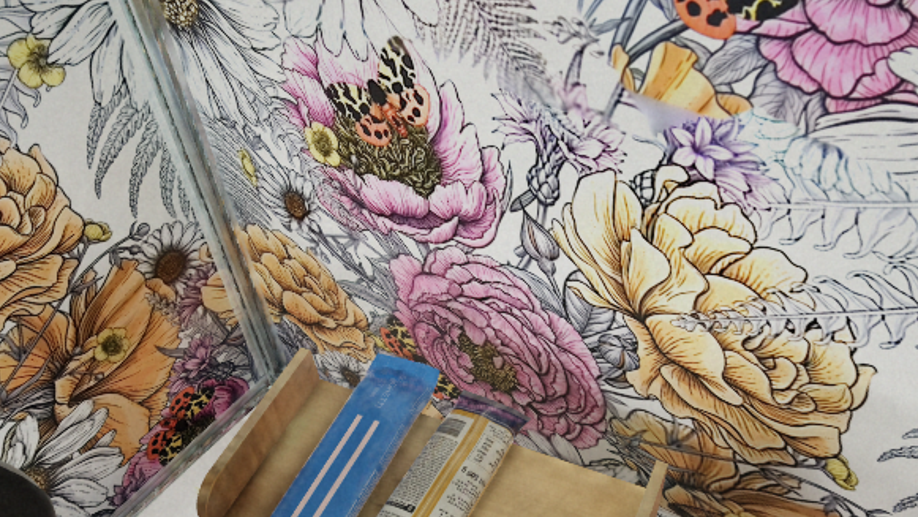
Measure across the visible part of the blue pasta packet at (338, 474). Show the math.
Actual size: about 7.2 cm
Edge pixels: (309, 456), (371, 494)
Size in pixels = sqrt((371 - 309)^2 + (494 - 456)^2) = 73 px
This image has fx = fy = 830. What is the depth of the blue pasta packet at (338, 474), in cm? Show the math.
Distance from the camera = focal length * actual size / size in pixels = 830 * 7.2 / 73 = 81.9 cm
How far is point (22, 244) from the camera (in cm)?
103.2
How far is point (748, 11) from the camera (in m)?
0.585
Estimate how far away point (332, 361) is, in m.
1.403
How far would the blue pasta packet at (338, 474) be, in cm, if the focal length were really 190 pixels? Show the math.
Distance from the camera = focal length * actual size / size in pixels = 190 * 7.2 / 73 = 18.7 cm
